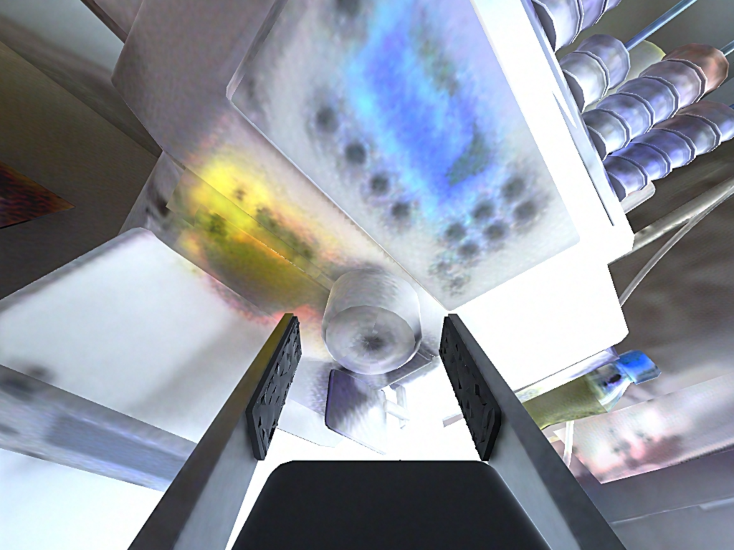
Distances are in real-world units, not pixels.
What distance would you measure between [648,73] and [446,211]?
96 millimetres

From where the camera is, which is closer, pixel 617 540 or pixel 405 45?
pixel 617 540

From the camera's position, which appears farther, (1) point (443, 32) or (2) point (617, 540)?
(1) point (443, 32)

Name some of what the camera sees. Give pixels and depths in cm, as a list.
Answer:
- flat rounded slab [344, 404]: 15.4 cm
- bobbin [591, 7]: 8.5 cm

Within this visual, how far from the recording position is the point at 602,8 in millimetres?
86

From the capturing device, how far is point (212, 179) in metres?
0.104

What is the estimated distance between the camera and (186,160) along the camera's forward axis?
100mm

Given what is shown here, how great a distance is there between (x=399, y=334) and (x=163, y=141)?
0.388 feet

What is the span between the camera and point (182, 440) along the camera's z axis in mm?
87

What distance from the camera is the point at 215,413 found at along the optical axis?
3.77 inches

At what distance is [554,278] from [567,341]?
6.3 centimetres

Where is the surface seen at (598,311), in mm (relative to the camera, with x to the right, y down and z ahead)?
(139, 22, 155)

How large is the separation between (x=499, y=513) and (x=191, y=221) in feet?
0.451

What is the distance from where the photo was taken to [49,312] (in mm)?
79

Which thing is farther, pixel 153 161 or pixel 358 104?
pixel 153 161

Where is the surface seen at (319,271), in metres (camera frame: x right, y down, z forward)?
(-0.024, -0.002, 0.131)

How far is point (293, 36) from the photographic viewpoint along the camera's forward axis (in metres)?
0.076

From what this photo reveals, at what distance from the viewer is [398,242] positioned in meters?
0.118
